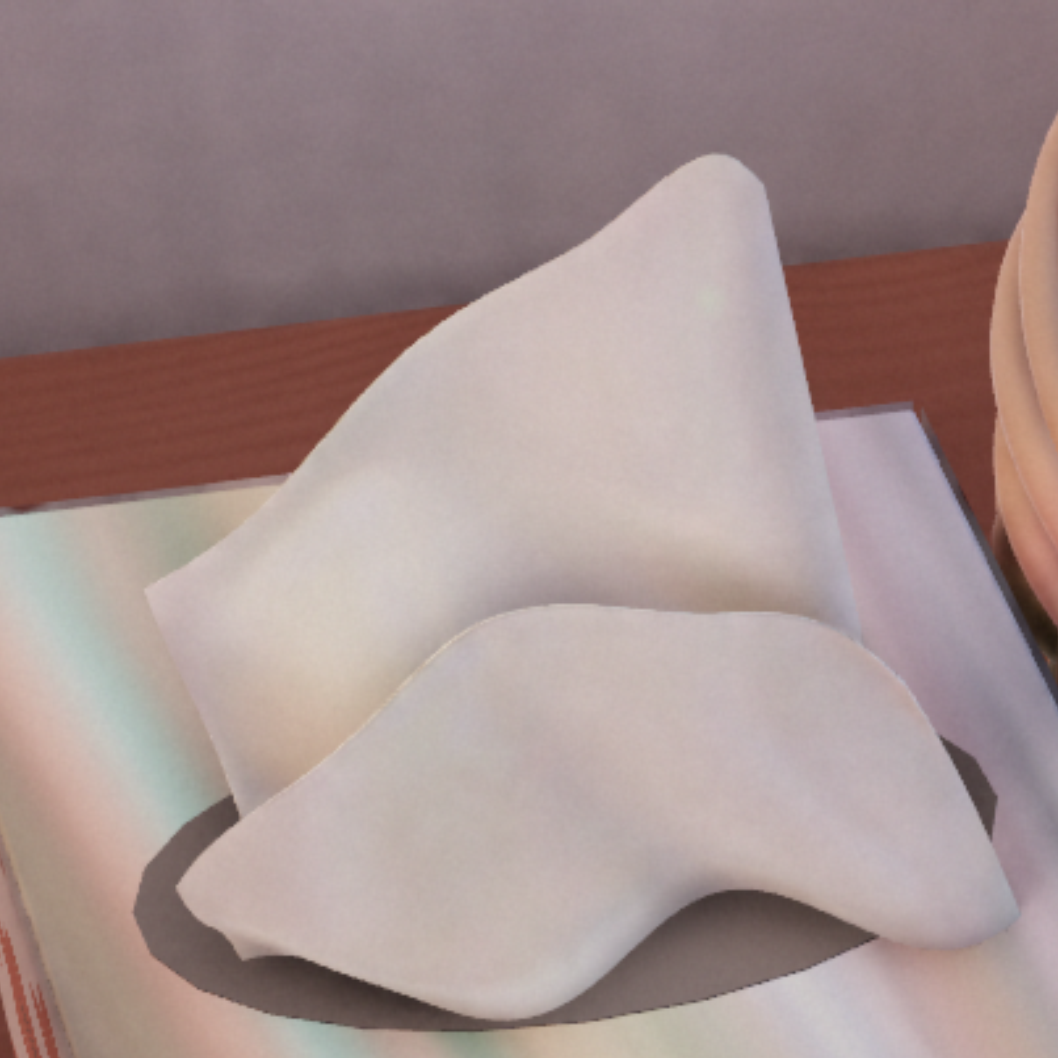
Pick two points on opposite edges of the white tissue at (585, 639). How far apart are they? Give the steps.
True span ≈ 6.2 cm
Opposite edges: (223, 768), (842, 549)
Apparent span = √((842 − 223)² + (768 − 549)²) = 657 px
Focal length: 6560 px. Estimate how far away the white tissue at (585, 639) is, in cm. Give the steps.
Depth = focal length × true span ÷ apparent span = 6560 × 6.2 ÷ 657 = 61.9 cm
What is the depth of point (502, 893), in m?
0.584
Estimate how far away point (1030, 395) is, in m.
0.637
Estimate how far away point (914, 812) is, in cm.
58.5
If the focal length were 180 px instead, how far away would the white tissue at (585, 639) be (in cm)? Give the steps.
Depth = focal length × true span ÷ apparent span = 180 × 6.2 ÷ 657 = 1.7 cm
